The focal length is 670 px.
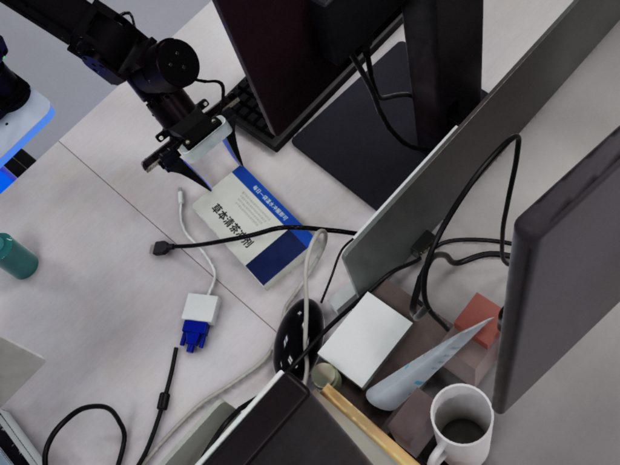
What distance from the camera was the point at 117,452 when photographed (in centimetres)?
87.1

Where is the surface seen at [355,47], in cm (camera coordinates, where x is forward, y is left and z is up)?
(67.1, -4.5, 18.5)

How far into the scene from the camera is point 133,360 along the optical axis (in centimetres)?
92.6

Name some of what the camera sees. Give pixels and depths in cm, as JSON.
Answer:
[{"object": "white mug", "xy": [465, 416], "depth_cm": 78.4}, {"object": "brown box", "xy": [413, 435], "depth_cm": 70.7}, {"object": "black cable", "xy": [161, 246], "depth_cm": 98.3}, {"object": "squeeze tube", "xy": [386, 398], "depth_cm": 75.0}, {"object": "small box", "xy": [366, 352], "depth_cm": 79.1}]

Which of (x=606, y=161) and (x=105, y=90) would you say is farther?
(x=105, y=90)

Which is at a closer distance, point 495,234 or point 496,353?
point 496,353

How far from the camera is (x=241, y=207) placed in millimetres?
977

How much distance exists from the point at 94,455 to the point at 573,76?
85.4cm

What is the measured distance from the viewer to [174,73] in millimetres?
861

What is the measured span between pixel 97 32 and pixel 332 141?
36.2 centimetres

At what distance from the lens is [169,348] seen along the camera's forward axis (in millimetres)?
923

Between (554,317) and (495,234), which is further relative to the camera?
(495,234)

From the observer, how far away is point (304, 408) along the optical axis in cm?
27.9

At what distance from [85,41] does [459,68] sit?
0.47 metres

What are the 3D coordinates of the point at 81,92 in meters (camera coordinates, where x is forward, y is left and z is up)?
(2.246, 0.766, 0.470)

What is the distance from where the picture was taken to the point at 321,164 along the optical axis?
39.33 inches

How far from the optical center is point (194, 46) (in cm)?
117.6

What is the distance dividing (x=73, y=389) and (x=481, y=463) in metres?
0.55
